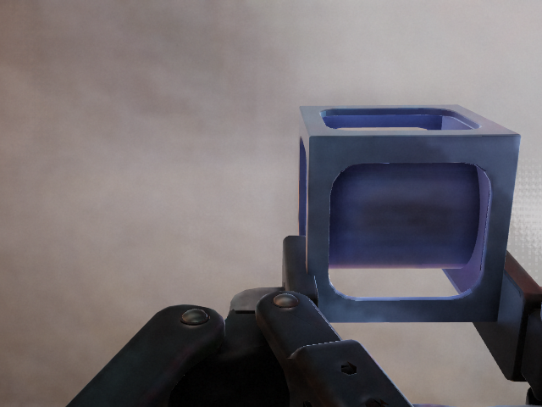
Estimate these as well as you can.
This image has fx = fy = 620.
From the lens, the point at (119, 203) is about 23.4 cm away.
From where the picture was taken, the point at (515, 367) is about 13.6 cm away.
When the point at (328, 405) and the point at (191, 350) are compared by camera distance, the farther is the point at (191, 350).
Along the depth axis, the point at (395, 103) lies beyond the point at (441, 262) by 7.0 cm.
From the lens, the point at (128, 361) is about 10.3 cm away.
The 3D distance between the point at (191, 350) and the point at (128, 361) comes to 1.1 cm.
